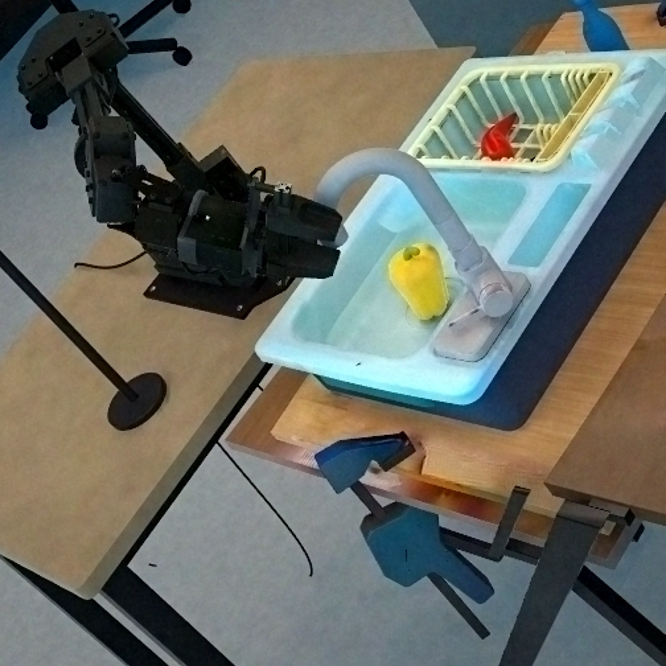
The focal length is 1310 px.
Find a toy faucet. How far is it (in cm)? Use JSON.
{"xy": [505, 287], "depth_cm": 99.0}
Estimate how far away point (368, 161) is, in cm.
94.5
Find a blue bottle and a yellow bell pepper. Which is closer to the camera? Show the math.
Blue bottle: pixel (593, 28), depth ≈ 125.0 cm
Yellow bell pepper: pixel (418, 270), depth ≈ 113.5 cm
Comparison: 113.5 < 125.0
Closer to the camera: yellow bell pepper
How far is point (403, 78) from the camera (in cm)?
159.2
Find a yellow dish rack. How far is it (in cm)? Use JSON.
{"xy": [566, 136], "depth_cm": 115.3}
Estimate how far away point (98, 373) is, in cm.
153.2
